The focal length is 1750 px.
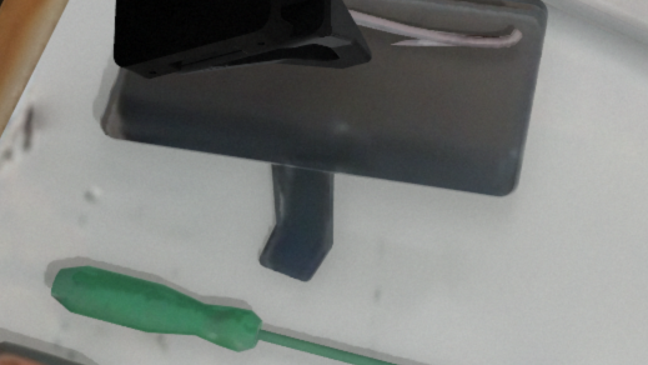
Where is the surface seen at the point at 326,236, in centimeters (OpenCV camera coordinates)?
(0.1, 2.2, 70.3)

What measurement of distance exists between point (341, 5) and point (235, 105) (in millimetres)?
118

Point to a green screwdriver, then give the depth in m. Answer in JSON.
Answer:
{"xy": [106, 291], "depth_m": 0.690}

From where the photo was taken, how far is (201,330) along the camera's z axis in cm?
68.7

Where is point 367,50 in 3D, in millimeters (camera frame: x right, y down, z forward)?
(16, -49, 647)

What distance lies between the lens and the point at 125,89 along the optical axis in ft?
2.343

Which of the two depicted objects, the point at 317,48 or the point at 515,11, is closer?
the point at 317,48

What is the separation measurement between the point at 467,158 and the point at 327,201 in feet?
0.195

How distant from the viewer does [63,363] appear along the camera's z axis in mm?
682

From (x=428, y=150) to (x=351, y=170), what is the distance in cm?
3.2

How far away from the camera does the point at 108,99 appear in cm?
71.7

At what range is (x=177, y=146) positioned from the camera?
0.707 meters

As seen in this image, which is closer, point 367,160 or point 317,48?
point 317,48

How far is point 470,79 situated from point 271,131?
8.3 centimetres

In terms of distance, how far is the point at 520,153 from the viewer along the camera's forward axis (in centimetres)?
69.5

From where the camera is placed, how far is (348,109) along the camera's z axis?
705 millimetres

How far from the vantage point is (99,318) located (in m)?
0.690

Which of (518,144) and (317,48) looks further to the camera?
(518,144)
